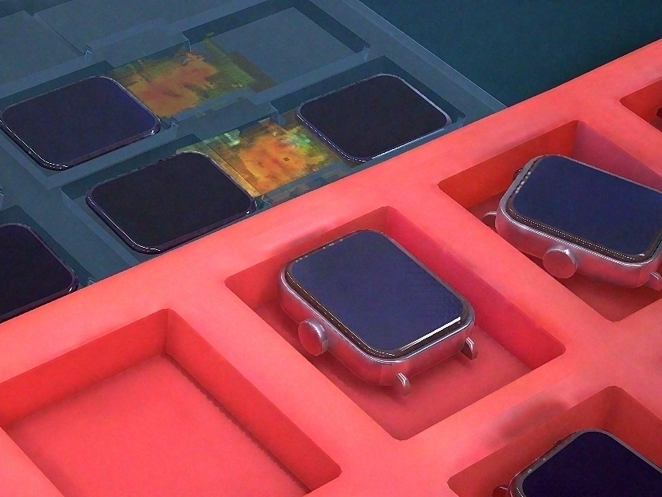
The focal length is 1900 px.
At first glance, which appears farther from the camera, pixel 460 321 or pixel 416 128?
pixel 416 128

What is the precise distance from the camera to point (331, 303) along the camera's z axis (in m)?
0.461

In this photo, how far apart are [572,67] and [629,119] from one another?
7.1 cm

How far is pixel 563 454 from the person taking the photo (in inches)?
16.89

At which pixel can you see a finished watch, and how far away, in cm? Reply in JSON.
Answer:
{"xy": [379, 342], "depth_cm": 45.3}

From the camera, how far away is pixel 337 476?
42.0 centimetres

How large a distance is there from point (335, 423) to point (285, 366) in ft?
0.069

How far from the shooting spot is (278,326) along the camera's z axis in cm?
47.2

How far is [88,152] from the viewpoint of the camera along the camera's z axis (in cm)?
53.1

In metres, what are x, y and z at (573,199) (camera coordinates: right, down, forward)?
(0.064, -0.013, 0.502)

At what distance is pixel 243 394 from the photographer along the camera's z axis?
44.0cm

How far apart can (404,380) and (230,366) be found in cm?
4.2

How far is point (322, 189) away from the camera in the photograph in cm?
49.3

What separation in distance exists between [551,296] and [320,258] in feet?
0.190

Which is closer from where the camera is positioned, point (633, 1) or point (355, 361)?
point (355, 361)

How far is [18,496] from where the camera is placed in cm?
40.2

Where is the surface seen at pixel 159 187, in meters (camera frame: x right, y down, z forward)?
(-0.047, -0.017, 0.522)

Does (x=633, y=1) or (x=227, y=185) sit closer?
(x=227, y=185)
